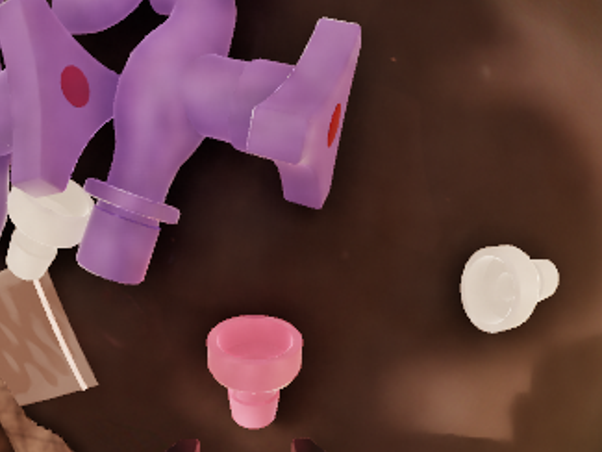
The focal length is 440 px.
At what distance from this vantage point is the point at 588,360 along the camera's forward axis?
142 mm

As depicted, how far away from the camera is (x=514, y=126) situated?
0.135 metres

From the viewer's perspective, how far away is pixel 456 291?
134mm

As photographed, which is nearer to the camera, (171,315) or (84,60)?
(84,60)

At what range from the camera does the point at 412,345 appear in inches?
5.25

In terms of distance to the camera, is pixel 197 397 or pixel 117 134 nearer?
pixel 117 134

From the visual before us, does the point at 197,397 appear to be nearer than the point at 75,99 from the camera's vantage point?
No

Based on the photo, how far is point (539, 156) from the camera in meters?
0.137

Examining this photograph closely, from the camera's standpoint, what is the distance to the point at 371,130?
130mm

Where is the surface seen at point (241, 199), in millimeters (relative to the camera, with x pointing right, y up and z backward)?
(-17, 8, -127)

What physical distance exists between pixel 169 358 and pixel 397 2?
0.133m

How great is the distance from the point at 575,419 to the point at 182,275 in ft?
0.514

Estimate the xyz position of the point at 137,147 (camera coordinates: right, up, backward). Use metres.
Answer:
(-0.039, 0.018, -0.100)

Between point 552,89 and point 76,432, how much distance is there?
199mm

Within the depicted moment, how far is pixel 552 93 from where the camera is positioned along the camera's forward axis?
137mm

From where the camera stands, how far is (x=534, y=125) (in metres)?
0.136

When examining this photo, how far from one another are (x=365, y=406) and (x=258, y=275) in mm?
55
